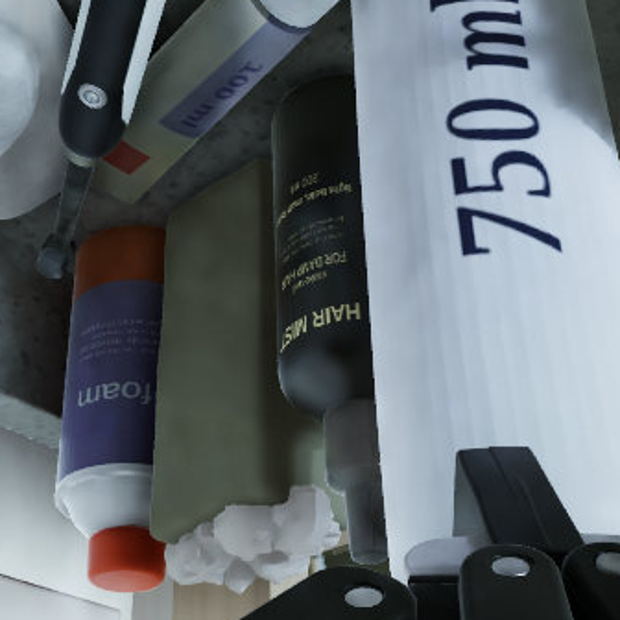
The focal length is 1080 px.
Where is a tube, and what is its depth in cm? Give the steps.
Location: (229, 21)
Opposite edges: (156, 51), (221, 116)
Span in the image = √((221 - 156)² + (116 - 51)²) = 92 px
Physical span ≈ 3.1 cm
Distance = focal length × physical span / span in the image = 1080 × 3.1 / 92 = 36.4 cm
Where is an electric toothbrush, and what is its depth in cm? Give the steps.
Location: (104, 45)
Opposite edges: (61, 91), (132, 111)
Span in the image = √((132 - 61)² + (111 - 91)²) = 74 px
Physical span ≈ 2.5 cm
Distance = focal length × physical span / span in the image = 1080 × 2.5 / 74 = 36.5 cm
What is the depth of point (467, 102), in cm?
27.9
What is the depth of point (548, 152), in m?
0.27
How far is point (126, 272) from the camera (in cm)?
45.8
